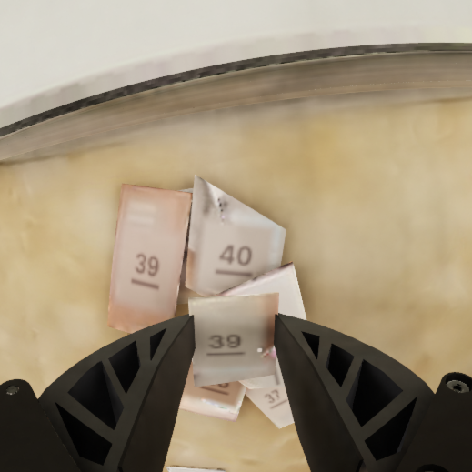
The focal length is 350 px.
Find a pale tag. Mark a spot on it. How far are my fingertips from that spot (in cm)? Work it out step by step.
Where the fingertips would meet: at (234, 342), depth ≈ 11.5 cm
Pale tag: at (247, 324), depth ≈ 11.1 cm
Ahead = object depth - fingertip depth = 11.1 - 11.5 = -0.4 cm
Right of the fingertips ≈ 0.4 cm
Down from the fingertips ≈ -0.8 cm
Distance = √(ahead² + right² + down²) = √((-0.4)² + 0.4² + (-0.8)²) = 1.0 cm
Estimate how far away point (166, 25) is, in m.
0.072
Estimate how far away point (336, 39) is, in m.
0.072
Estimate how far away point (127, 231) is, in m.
0.146
